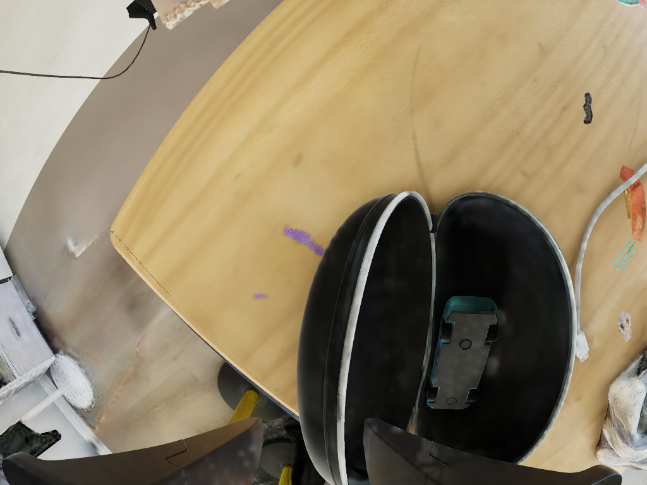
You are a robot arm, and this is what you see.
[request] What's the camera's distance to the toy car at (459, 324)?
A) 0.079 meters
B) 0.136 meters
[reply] B
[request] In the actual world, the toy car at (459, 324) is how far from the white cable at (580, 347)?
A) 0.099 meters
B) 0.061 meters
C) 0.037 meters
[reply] A
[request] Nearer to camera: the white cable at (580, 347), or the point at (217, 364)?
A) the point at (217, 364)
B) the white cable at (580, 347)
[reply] B
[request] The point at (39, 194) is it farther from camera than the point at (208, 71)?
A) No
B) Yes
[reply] B
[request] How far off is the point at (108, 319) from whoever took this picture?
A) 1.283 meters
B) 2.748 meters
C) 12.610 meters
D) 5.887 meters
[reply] A
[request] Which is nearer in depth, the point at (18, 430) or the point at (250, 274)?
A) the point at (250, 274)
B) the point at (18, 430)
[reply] A
